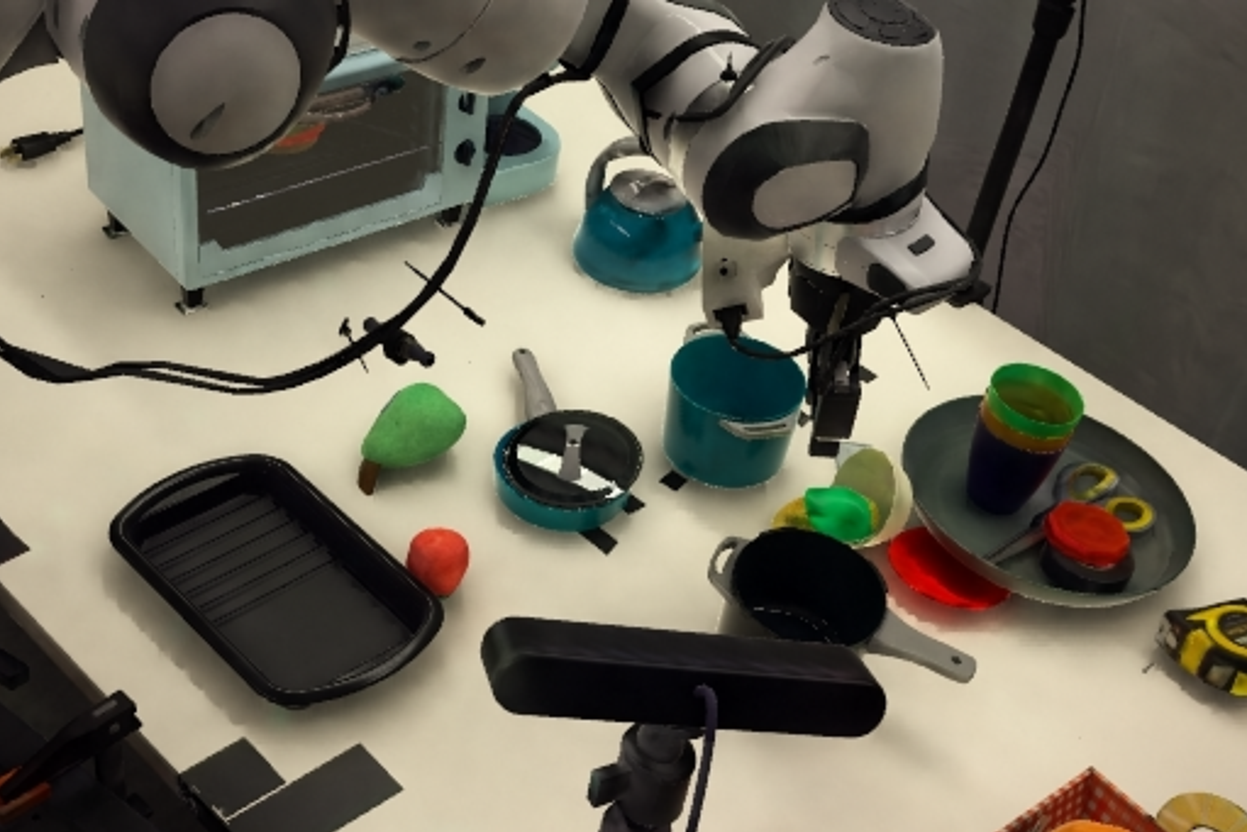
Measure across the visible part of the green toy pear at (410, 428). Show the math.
Real size ≈ 8.8 cm
Opposite edges: (361, 461), (453, 400)
Size in pixels = √((453 − 361)² + (461 − 400)²) = 110 px
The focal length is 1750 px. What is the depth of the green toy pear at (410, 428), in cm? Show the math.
Distance = focal length × real size ÷ size in pixels = 1750 × 8.8 ÷ 110 = 140.0 cm
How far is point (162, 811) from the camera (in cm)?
206.4
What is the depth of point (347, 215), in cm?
157.3
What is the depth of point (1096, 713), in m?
1.315
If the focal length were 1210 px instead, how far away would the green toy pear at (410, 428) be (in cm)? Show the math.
Distance = focal length × real size ÷ size in pixels = 1210 × 8.8 ÷ 110 = 96.8 cm
